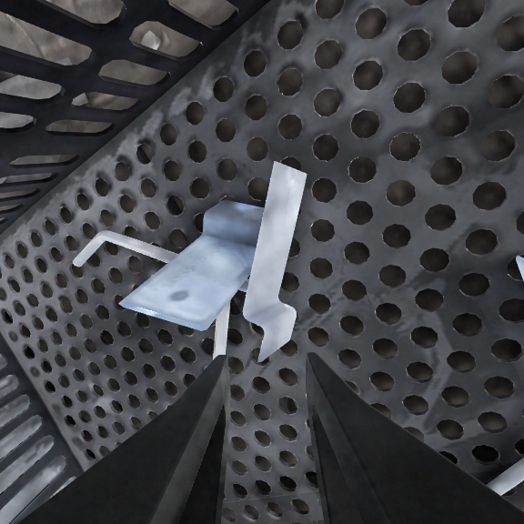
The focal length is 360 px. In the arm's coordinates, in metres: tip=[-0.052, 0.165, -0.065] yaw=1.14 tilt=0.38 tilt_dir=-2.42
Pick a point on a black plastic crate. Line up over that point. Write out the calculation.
Black plastic crate: at (186, 76)
Going straight down, the gripper lands at: (286, 337)
Offset right in the picture ≈ -0.041 m
Offset up in the picture ≈ 0.094 m
Picture right, in the arm's axes = (cos(yaw), sin(yaw)) = (cos(1.14), sin(1.14)) = (0.418, 0.909)
Picture up, in the arm's axes = (-sin(yaw), cos(yaw)) = (-0.909, 0.418)
Move = offset right × picture right + offset up × picture up = -0.041 × (0.418, 0.909) + 0.094 × (-0.909, 0.418) = (-0.103, 0.002) m
New position = tip + move = (-0.052, 0.165) + (-0.103, 0.002) = (-0.155, 0.167) m
Distance to move = √((-0.103)² + 0.002²) = 0.103 m
Lined up before the move (within 0.02 m)? 0.103 ≥ 0.02, so no
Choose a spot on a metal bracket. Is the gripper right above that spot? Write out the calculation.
Metal bracket: at (282, 202)
Going straight down, the gripper lands at: (286, 337)
Offset right in the picture ≈ 0.001 m
Offset up in the picture ≈ 0.050 m
Picture right, in the arm's axes = (cos(yaw), sin(yaw)) = (cos(1.14), sin(1.14)) = (0.418, 0.909)
Picture up, in the arm's axes = (-sin(yaw), cos(yaw)) = (-0.909, 0.418)
Move = offset right × picture right + offset up × picture up = 0.001 × (0.418, 0.909) + 0.050 × (-0.909, 0.418) = (-0.045, 0.022) m
New position = tip + move = (-0.052, 0.165) + (-0.045, 0.022) = (-0.097, 0.187) m
Distance to move = √((-0.045)² + 0.022²) = 0.050 m
Lined up (within 0.02 m)? 0.050 ≥ 0.02, so no
